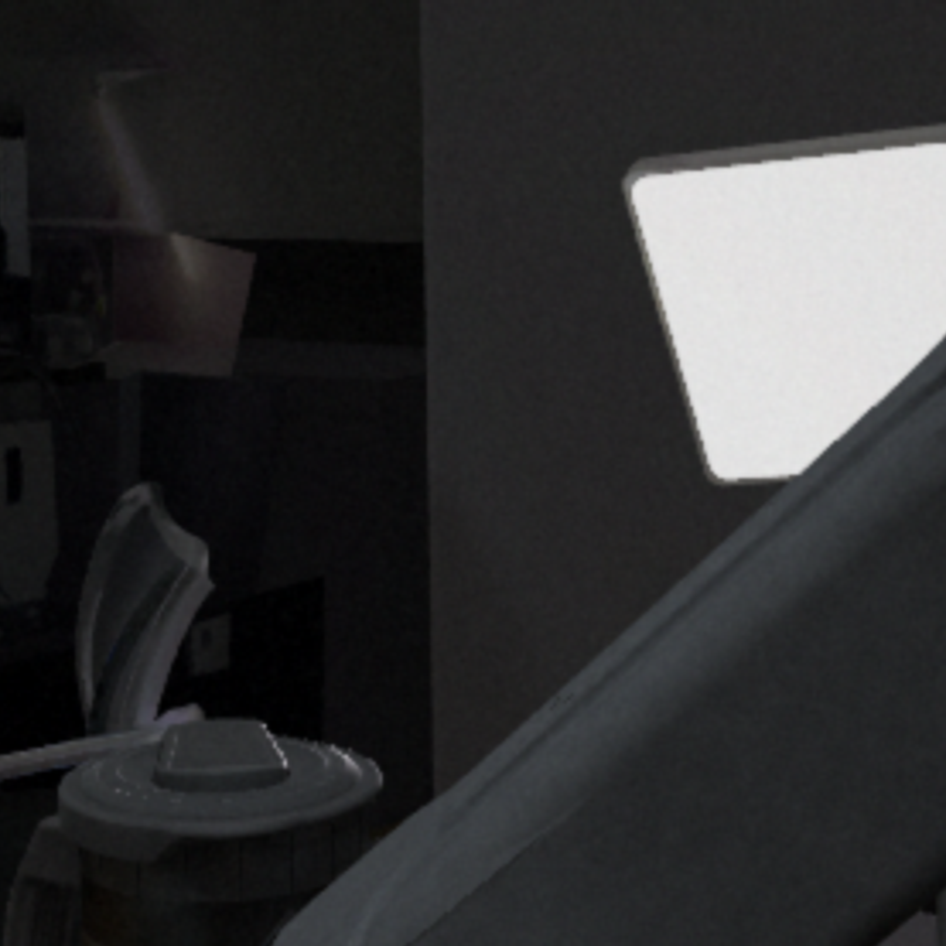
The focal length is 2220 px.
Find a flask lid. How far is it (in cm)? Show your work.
Pixel: (151, 804)
Endpoints: (58, 817), (344, 749)
Span in pixels = √((344 - 58)² + (817 - 749)²) = 294 px
Physical span ≈ 8.1 cm
Distance = focal length × physical span / span in pixels = 2220 × 8.1 / 294 = 61.2 cm
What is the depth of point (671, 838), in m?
0.31
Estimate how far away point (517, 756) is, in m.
0.32
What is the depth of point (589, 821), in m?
0.31
